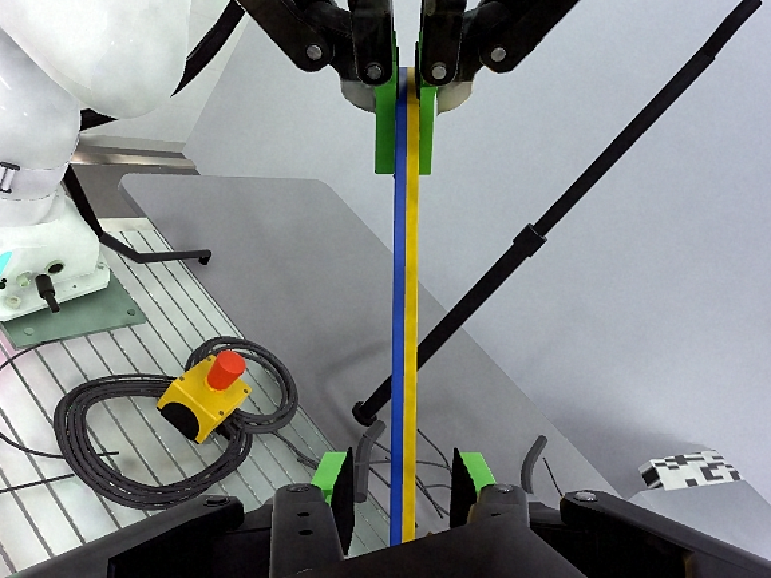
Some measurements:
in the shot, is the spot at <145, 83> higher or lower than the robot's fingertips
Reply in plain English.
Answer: In the shot, the spot at <145, 83> appears higher than the robot's fingertips.
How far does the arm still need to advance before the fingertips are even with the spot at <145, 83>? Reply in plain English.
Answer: Roughly 10.6in ahead of the tips.
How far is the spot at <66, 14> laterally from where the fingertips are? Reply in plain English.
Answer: About 10.1in to the left, I think.
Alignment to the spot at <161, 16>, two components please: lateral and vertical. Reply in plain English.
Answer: Approximately 7.7in to the left and 11.7in up.
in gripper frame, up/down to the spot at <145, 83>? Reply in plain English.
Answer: You need 9.7in up.
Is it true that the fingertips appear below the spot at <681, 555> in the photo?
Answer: No.
